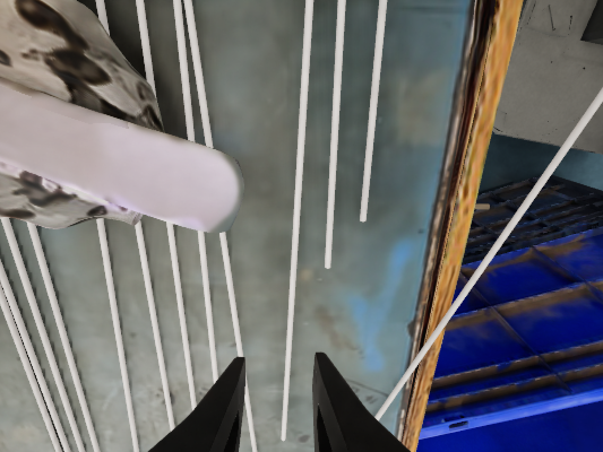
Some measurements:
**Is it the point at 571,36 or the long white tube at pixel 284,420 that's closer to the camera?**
That would be the long white tube at pixel 284,420.

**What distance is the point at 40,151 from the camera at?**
Looks like 8.0 cm.

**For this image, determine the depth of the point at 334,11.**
10.8 cm from the camera.

